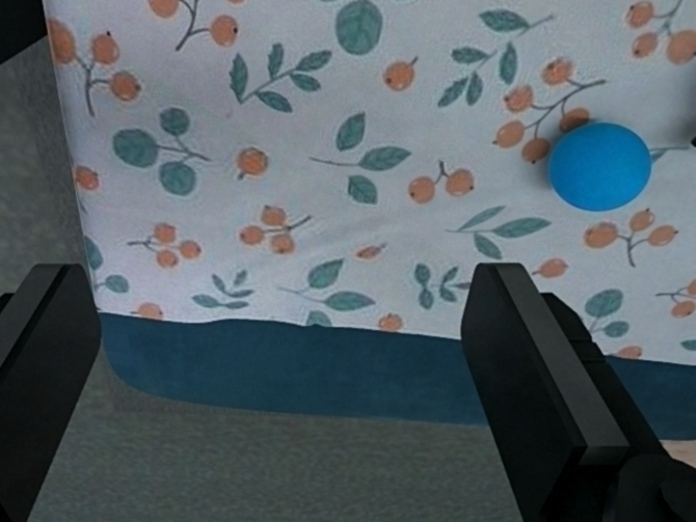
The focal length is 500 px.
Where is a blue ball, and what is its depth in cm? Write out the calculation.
Position in the image: (606, 152)
Opposite edges: (600, 122), (600, 211)
Apparent size = 211 - 122 = 89 px
Physical size ≈ 6.2 cm
Distance = focal length · physical size / apparent size = 500 · 6.2 / 89 = 34.8 cm
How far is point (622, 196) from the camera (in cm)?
33.9
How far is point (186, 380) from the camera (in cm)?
56.0
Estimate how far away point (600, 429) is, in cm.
6.2
